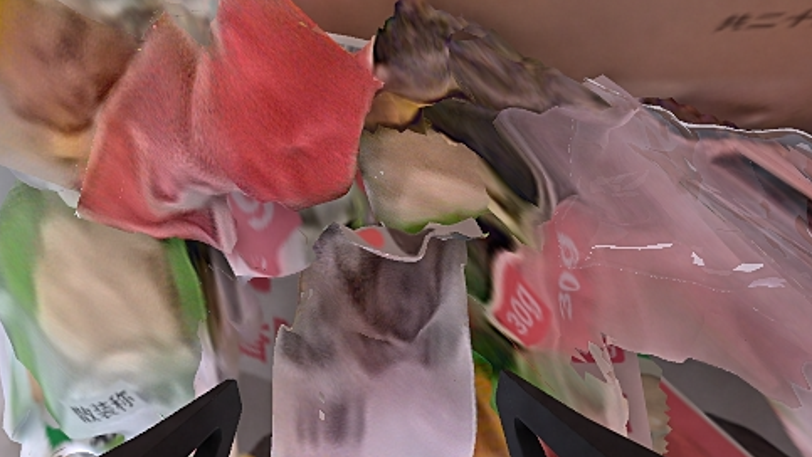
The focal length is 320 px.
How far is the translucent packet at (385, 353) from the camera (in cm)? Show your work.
Actual span ≈ 7.7 cm
Edges: (274, 347), (472, 359)
Span in pixels = √((472 - 274)² + (359 - 347)²) = 198 px
Distance = focal length · actual span / span in pixels = 320 · 7.7 / 198 = 12.4 cm
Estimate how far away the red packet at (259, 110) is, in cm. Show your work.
Actual span ≈ 6.8 cm
Edges: (214, 159), (328, 36)
Span in pixels = √((328 - 214)² + (159 - 36)²) = 168 px
Distance = focal length · actual span / span in pixels = 320 · 6.8 / 168 = 13.0 cm
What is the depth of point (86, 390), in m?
0.131
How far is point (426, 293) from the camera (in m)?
0.124
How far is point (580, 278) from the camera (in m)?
0.137
